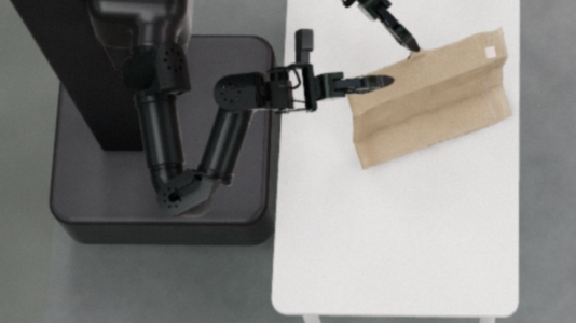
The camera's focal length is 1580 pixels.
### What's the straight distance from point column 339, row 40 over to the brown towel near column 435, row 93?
~0.35m

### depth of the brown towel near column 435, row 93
~3.81m

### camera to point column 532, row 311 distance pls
~4.57m

